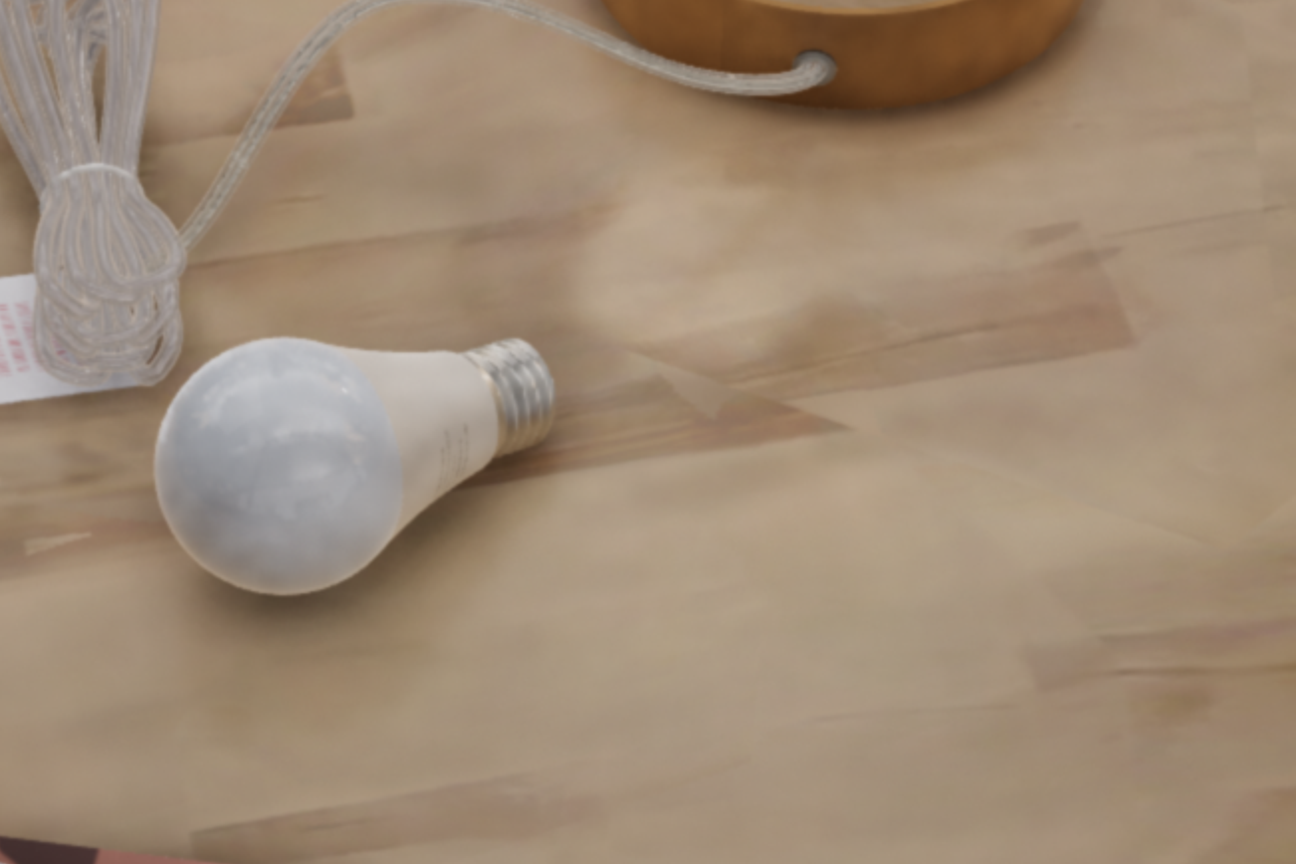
I'm curious how wide the white lightbulb is.
1. 9.9 cm
2. 5.2 cm
2.
Quick one: depth of the bundled clear lamp cord at (6, 321)?
1. 56.0 cm
2. 104.7 cm
3. 365.7 cm
4. 195.7 cm
2.
i need the depth for the white lightbulb
1. 94.4 cm
2. 152.1 cm
1.
